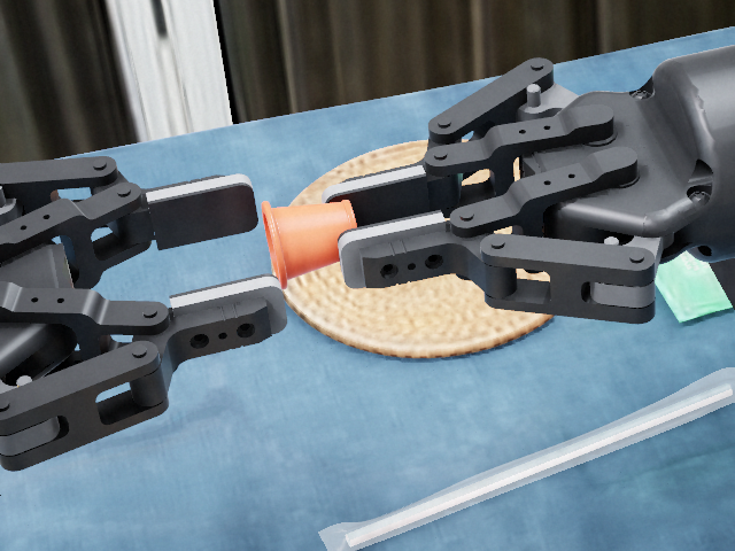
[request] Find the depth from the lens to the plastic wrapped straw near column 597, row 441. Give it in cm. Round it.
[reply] 93 centimeters
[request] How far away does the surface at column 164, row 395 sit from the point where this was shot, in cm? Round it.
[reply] 72 centimeters
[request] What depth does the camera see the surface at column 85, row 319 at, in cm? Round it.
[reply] 72 centimeters
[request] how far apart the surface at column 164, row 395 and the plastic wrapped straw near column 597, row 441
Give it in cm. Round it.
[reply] 27 centimeters
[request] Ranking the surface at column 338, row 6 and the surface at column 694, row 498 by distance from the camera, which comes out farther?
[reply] the surface at column 338, row 6
